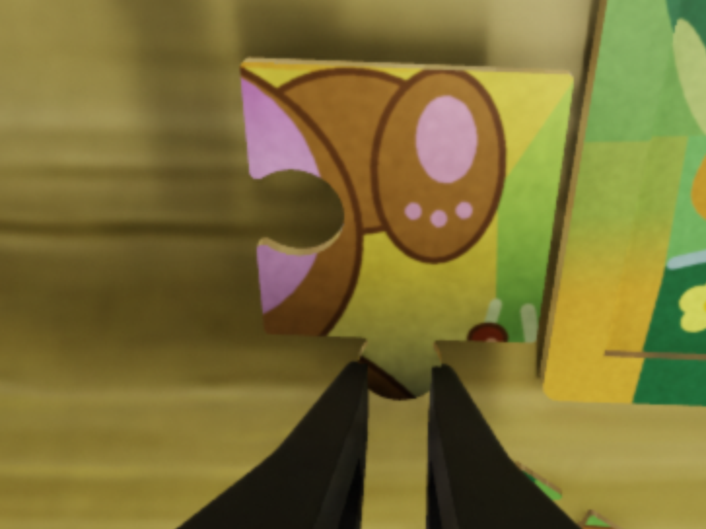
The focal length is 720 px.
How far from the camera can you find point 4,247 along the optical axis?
148mm

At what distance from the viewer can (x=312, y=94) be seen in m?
0.09

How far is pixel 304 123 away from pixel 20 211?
0.252 feet

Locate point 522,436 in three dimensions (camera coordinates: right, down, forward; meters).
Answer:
(0.039, 0.039, 0.163)

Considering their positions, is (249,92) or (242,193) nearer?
(249,92)

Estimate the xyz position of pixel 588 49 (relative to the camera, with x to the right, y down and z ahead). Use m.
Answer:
(0.039, -0.036, 0.115)

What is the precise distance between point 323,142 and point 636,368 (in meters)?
0.09

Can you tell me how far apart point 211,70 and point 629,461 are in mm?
126

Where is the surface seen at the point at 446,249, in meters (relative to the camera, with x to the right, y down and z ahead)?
(0.013, -0.002, 0.099)

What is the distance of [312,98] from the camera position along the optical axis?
0.09m

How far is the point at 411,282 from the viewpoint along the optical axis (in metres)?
0.10

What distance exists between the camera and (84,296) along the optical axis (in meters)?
0.15

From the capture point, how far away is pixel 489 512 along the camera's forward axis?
69 mm

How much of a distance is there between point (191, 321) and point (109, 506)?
65mm

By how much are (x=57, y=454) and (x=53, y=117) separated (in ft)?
0.28

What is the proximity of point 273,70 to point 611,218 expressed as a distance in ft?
0.23

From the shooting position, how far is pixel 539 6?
11.2 cm

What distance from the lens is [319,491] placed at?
73 mm

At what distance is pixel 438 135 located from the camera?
3.56 inches
